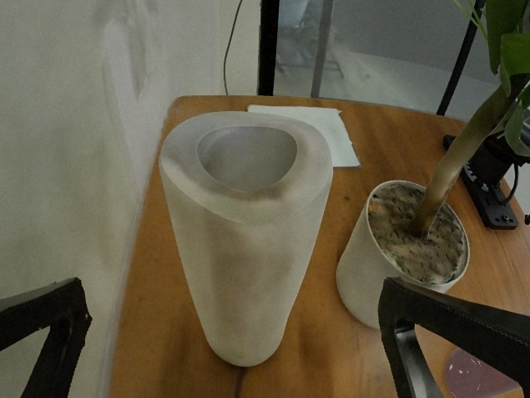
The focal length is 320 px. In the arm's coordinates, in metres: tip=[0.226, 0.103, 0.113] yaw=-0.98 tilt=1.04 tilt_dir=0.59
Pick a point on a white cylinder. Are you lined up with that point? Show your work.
White cylinder: at (257, 255)
Going straight down, the gripper lands at: (231, 387)
Offset right in the image ≈ 0.011 m
Offset up in the image ≈ 0.030 m
Image right, in the arm's axes = (cos(yaw), sin(yaw)) = (cos(-0.98), sin(-0.98)) = (0.557, -0.830)
Image up, in the arm's axes = (-sin(yaw), cos(yaw)) = (0.830, 0.557)
Move = offset right · image right + offset up · image up = 0.011 · (0.557, -0.830) + 0.030 · (0.830, 0.557) = (0.031, 0.008) m
Target = tip + move = (0.226, 0.103) + (0.031, 0.008) = (0.257, 0.111) m
Length of the move = √(0.031² + 0.008²) = 0.032 m
Lined up (within 0.02 m)? 0.032 ≥ 0.02, so no
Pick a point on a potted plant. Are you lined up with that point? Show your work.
Potted plant: at (429, 230)
Going straight down, the gripper lands at: (231, 387)
Offset right in the image ≈ 0.167 m
Offset up in the image ≈ 0.099 m
Image right, in the arm's axes = (cos(yaw), sin(yaw)) = (cos(-0.98), sin(-0.98)) = (0.557, -0.830)
Image up, in the arm's axes = (-sin(yaw), cos(yaw)) = (0.830, 0.557)
Move = offset right · image right + offset up · image up = 0.167 · (0.557, -0.830) + 0.099 · (0.830, 0.557) = (0.175, -0.083) m
Target = tip + move = (0.226, 0.103) + (0.175, -0.083) = (0.401, 0.020) m
Length of the move = √(0.175² + (-0.083)²) = 0.194 m
Lined up (within 0.02 m)? 0.194 ≥ 0.02, so no
